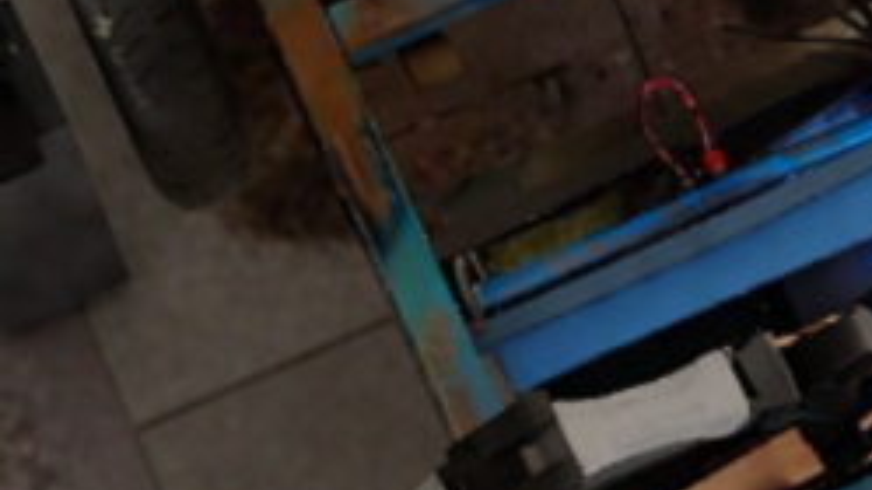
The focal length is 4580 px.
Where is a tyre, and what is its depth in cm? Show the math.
Position in the image: (127, 8)
Edges: (98, 69), (206, 21)
Apparent size = sqrt((206 - 98)^2 + (69 - 21)^2) = 118 px
Real size ≈ 11.5 cm
Depth = focal length * real size / apparent size = 4580 * 11.5 / 118 = 446.4 cm
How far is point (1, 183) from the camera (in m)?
4.257
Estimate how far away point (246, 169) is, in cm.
458.5
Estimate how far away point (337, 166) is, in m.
4.314
